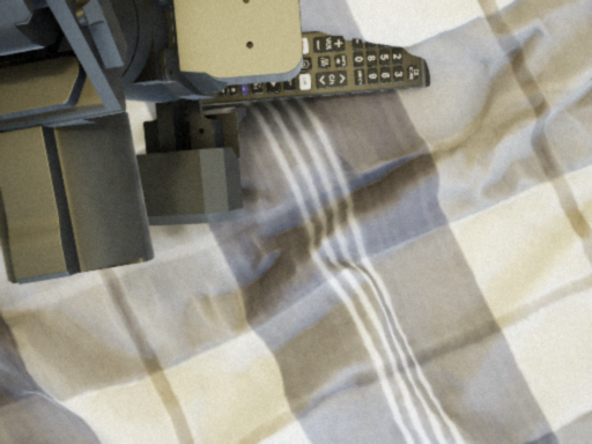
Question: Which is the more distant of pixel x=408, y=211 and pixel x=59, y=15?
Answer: pixel x=408, y=211

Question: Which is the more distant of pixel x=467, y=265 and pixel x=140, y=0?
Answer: pixel x=467, y=265

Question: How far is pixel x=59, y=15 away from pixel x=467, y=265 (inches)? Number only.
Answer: 13.1

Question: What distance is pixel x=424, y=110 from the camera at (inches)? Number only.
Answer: 17.9

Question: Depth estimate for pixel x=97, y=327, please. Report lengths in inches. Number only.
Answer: 18.0

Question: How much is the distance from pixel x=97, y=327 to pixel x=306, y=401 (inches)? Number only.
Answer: 6.1

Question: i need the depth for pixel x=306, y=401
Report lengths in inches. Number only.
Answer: 16.6

